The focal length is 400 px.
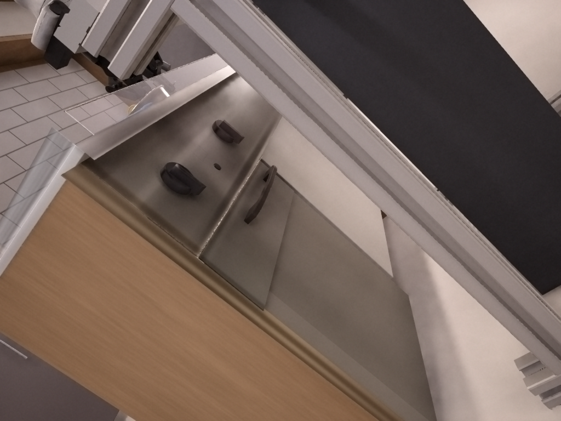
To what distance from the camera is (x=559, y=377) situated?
0.403 meters

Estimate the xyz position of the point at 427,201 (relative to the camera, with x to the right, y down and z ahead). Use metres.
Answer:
(0.123, -0.008, 0.337)

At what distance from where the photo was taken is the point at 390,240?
93.6 centimetres

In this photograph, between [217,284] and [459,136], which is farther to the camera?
[459,136]

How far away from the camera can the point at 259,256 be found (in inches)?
18.51

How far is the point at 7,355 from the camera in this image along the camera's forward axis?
1455 mm

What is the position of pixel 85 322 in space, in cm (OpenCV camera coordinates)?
(-22.1, 12.7, 45.3)

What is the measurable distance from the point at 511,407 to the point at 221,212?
0.402 meters

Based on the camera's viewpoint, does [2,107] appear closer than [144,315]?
No

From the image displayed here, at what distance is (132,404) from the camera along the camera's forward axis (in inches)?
20.06

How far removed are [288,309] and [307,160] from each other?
1.459ft

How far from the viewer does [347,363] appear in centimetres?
46.1

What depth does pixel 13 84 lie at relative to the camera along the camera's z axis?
2.512 feet

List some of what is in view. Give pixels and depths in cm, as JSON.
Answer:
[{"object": "oven door", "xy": [256, 232], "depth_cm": 50.0}, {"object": "oven knob", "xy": [225, 129], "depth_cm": 61.0}]

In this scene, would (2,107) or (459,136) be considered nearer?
(459,136)

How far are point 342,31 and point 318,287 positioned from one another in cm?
30.8

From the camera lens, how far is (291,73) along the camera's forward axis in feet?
1.001

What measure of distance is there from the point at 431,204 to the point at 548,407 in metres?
0.276
